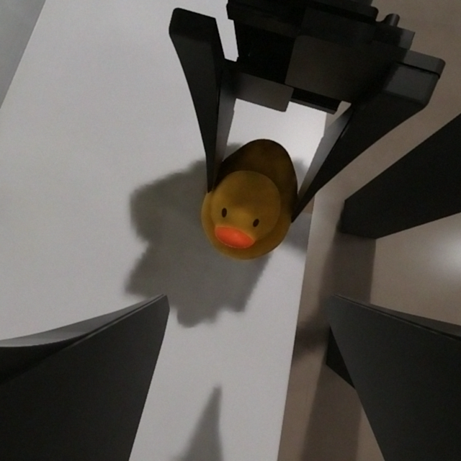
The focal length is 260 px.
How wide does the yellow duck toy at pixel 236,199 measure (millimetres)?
64
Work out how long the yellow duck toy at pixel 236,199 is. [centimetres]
9.2
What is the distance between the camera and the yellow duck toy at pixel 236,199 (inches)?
6.1
